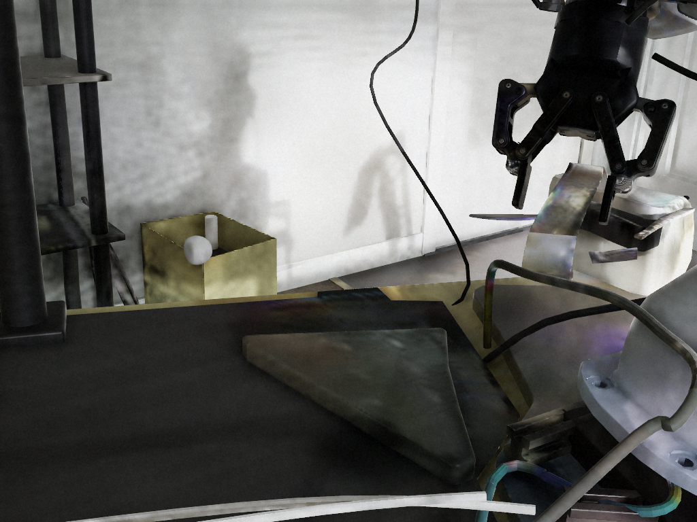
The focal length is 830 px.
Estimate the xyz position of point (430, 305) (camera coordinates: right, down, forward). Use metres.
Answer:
(0.072, 0.039, 0.735)

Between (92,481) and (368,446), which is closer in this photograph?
(92,481)

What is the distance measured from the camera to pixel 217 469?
0.498 m

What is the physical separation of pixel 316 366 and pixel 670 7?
40.3 centimetres

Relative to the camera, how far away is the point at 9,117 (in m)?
0.581

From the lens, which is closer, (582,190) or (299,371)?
(299,371)

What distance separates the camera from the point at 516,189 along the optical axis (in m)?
0.688

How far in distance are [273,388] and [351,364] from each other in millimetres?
58

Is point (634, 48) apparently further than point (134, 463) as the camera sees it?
Yes

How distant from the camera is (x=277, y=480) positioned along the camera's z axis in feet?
1.612

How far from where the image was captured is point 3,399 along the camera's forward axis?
55.9cm

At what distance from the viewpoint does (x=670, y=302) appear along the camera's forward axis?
1.539ft

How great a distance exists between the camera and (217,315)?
2.281ft

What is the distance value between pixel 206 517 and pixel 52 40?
65.91 inches

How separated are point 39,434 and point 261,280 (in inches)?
64.83

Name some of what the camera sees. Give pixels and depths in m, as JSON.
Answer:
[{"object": "grey cord", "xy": [678, 423], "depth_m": 0.394}, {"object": "tall shelves", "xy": [80, 228], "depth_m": 1.891}, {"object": "dark flat slab", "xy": [344, 380], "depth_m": 0.571}]

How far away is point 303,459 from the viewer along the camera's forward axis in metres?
0.512

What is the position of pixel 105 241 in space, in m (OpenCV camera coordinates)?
(-0.539, -0.043, 1.849)
